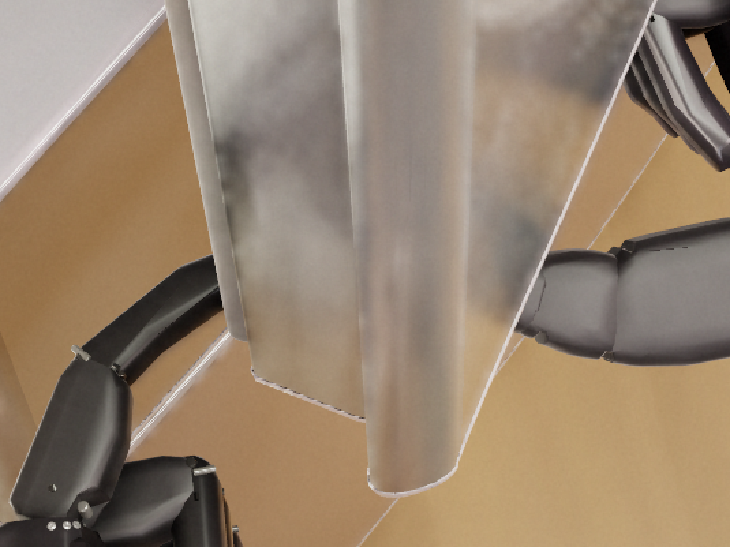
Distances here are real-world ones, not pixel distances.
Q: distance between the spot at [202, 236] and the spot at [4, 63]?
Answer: 22.7 centimetres
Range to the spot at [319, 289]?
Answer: 97.5 centimetres
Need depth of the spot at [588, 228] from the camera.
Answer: 207.8 centimetres
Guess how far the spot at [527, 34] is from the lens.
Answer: 84.3 centimetres
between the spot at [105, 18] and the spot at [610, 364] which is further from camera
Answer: The spot at [610, 364]
